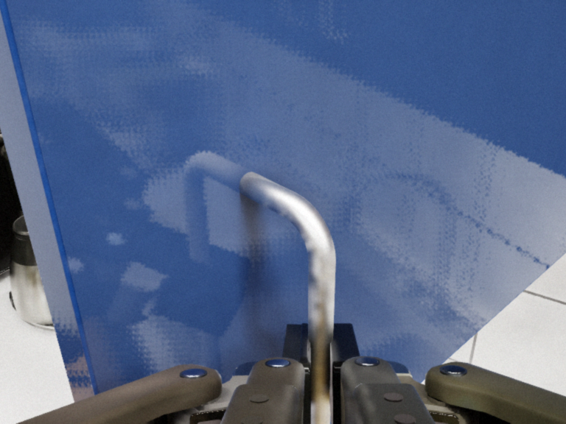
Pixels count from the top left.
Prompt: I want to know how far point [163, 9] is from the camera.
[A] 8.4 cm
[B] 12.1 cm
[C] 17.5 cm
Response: B

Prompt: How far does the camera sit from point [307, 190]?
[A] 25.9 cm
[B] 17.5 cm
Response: B

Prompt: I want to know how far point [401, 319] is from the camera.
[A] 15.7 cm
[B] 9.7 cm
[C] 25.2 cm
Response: C

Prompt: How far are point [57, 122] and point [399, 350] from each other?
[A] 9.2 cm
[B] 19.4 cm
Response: B

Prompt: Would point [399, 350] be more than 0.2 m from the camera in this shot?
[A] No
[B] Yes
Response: B

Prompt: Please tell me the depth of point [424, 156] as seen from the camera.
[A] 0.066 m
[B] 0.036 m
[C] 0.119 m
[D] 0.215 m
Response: D

